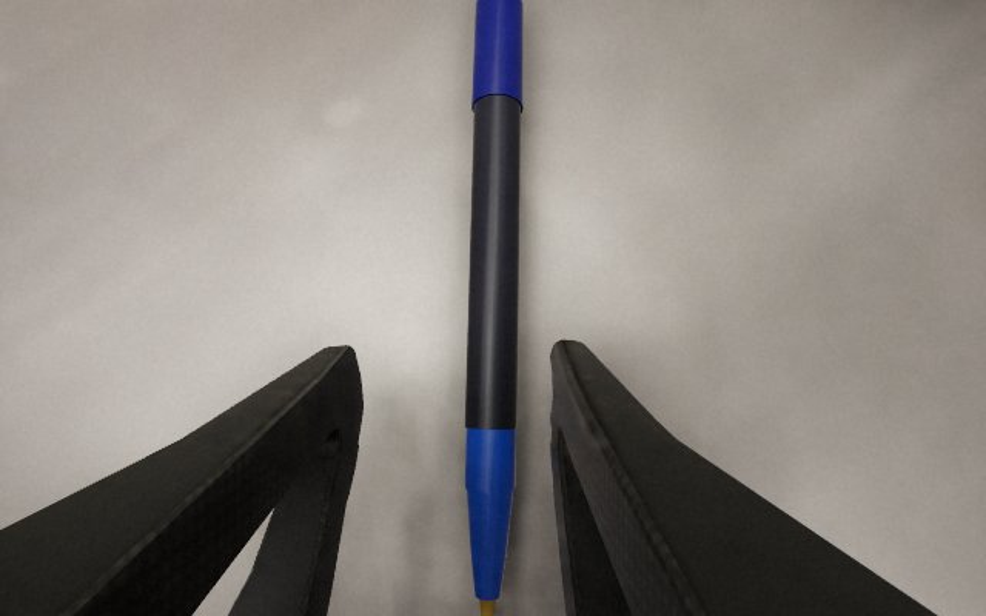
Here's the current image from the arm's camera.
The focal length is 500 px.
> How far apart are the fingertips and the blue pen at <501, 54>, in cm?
~6.9 cm.
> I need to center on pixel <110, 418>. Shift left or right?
Left.
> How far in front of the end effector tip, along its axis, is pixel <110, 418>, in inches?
~0.3 in.
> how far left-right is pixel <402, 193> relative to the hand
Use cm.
1.4 cm to the left.
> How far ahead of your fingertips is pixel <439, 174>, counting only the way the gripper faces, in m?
~0.046 m.
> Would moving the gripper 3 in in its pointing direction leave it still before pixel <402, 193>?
No.
